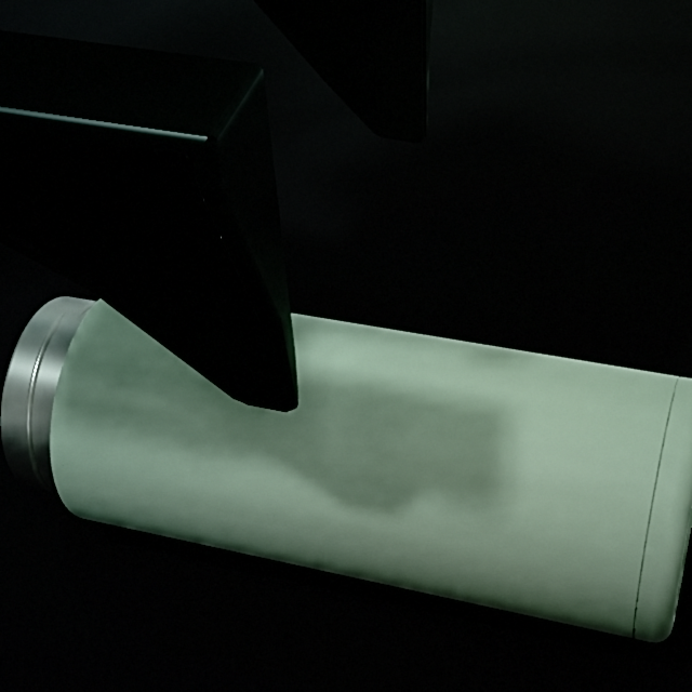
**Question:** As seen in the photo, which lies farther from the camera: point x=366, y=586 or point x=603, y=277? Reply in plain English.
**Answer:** Point x=603, y=277 is deeper.

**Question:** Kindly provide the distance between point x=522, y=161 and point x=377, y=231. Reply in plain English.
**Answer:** Looks like 0.072 m.

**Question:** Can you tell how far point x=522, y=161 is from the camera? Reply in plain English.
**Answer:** Its depth is about 0.509 m.

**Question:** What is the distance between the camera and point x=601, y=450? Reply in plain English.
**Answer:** 0.289 m or so.

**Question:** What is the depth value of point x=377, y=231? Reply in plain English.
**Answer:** The depth is 0.472 m.

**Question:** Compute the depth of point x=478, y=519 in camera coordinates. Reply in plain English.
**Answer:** The depth is 0.294 m.

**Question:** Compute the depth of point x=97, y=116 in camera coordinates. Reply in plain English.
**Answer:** Depth: 0.197 m.

